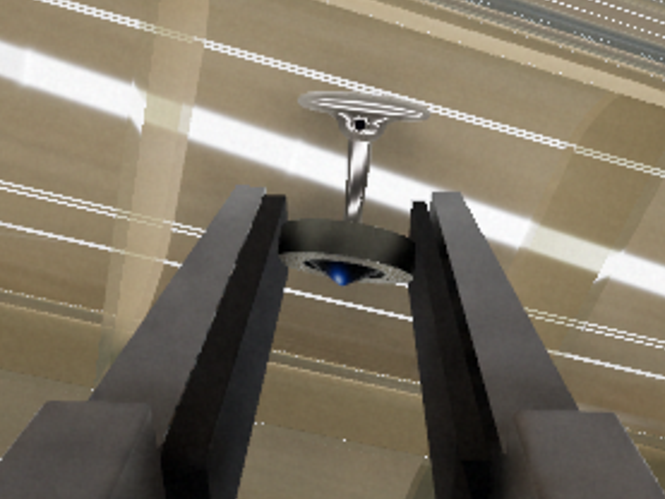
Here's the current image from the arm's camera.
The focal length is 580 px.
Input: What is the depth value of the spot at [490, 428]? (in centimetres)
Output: About 4.2 centimetres
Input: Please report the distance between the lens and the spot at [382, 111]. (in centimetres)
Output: About 6.8 centimetres
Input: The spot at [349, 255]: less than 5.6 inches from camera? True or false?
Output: True
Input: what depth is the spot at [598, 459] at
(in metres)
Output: About 0.033 metres
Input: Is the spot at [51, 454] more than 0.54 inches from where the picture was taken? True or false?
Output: True
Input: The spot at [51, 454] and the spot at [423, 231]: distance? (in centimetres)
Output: About 4.6 centimetres
